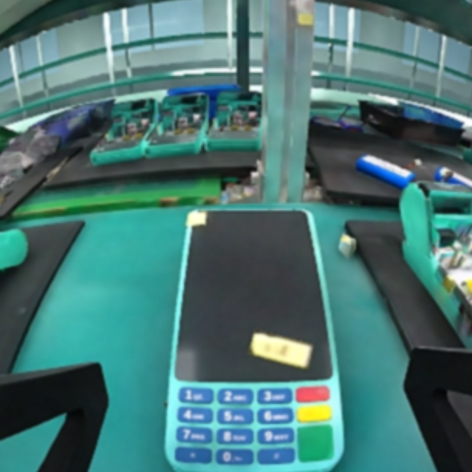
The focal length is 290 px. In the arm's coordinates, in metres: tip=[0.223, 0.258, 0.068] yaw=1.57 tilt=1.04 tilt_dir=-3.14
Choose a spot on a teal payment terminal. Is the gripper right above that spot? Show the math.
Teal payment terminal: pixel (270, 310)
Going straight down, the gripper lands at: (255, 430)
Offset right in the image ~ 0.008 m
Offset up in the image ~ 0.053 m
Image right, in the arm's axes = (cos(yaw), sin(yaw)) = (cos(1.57), sin(1.57)) = (0.001, 1.000)
Image up, in the arm's axes = (-sin(yaw), cos(yaw)) = (-1.000, 0.001)
Move = offset right * image right + offset up * image up = 0.008 * (0.001, 1.000) + 0.053 * (-1.000, 0.001) = (-0.053, 0.008) m
New position = tip + move = (0.223, 0.258) + (-0.053, 0.008) = (0.170, 0.266) m
Distance to move = sqrt((-0.053)**2 + 0.008**2) = 0.054 m
Lined up (within 0.02 m)? 0.054 >= 0.02, so no
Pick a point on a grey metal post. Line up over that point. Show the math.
Grey metal post: pixel (293, 16)
Going straight down, the gripper lands at: (255, 430)
Offset right in the image ~ 0.043 m
Offset up in the image ~ 0.240 m
Image right, in the arm's axes = (cos(yaw), sin(yaw)) = (cos(1.57), sin(1.57)) = (0.001, 1.000)
Image up, in the arm's axes = (-sin(yaw), cos(yaw)) = (-1.000, 0.001)
Move = offset right * image right + offset up * image up = 0.043 * (0.001, 1.000) + 0.240 * (-1.000, 0.001) = (-0.240, 0.043) m
New position = tip + move = (0.223, 0.258) + (-0.240, 0.043) = (-0.017, 0.301) m
Distance to move = sqrt((-0.240)**2 + 0.043**2) = 0.244 m
Lined up before moving (within 0.02 m)? 0.244 >= 0.02, so no
